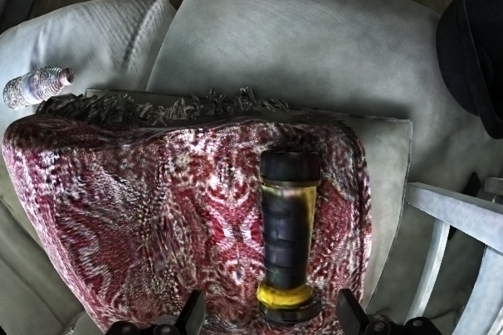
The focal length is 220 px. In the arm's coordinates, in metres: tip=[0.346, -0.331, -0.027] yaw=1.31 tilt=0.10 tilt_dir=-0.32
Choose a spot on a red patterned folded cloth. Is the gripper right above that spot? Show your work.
Red patterned folded cloth: at (109, 235)
Where the gripper would land: (269, 245)
Gap right in the picture ≈ -0.153 m
Gap up in the picture ≈ 0.009 m
Picture right, in the arm's axes = (cos(yaw), sin(yaw)) = (cos(1.31), sin(1.31)) = (0.258, 0.966)
Picture up, in the arm's axes = (-sin(yaw), cos(yaw)) = (-0.966, 0.258)
Move = gap right × picture right + gap up × picture up = -0.153 × (0.258, 0.966) + 0.009 × (-0.966, 0.258) = (-0.048, -0.145) m
Goal = tip + move = (0.346, -0.331) + (-0.048, -0.145) = (0.298, -0.476) m
Length of the move = √((-0.048)² + (-0.145)²) = 0.153 m
Lined up (within 0.02 m)? 0.153 ≥ 0.02, so no
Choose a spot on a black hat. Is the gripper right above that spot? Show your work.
Black hat: at (480, 59)
Where the gripper would land: (269, 245)
Gap right in the picture ≈ 0.300 m
Gap up in the picture ≈ 0.214 m
Picture right, in the arm's axes = (cos(yaw), sin(yaw)) = (cos(1.31), sin(1.31)) = (0.258, 0.966)
Picture up, in the arm's axes = (-sin(yaw), cos(yaw)) = (-0.966, 0.258)
Move = gap right × picture right + gap up × picture up = 0.300 × (0.258, 0.966) + 0.214 × (-0.966, 0.258) = (-0.129, 0.345) m
Goal = tip + move = (0.346, -0.331) + (-0.129, 0.345) = (0.217, 0.014) m
Length of the move = √((-0.129)² + 0.345²) = 0.368 m
Lined up (within 0.02 m)? 0.368 ≥ 0.02, so no
